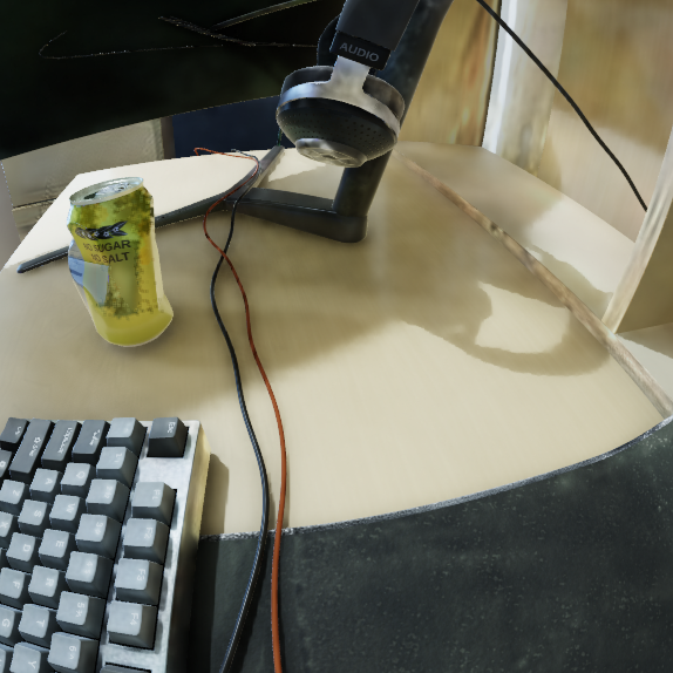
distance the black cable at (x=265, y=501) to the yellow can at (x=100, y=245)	18.4 cm
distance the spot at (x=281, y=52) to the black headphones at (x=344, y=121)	28.1 cm
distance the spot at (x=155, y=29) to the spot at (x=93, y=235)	26.7 cm
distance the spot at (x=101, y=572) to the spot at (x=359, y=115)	30.7 cm
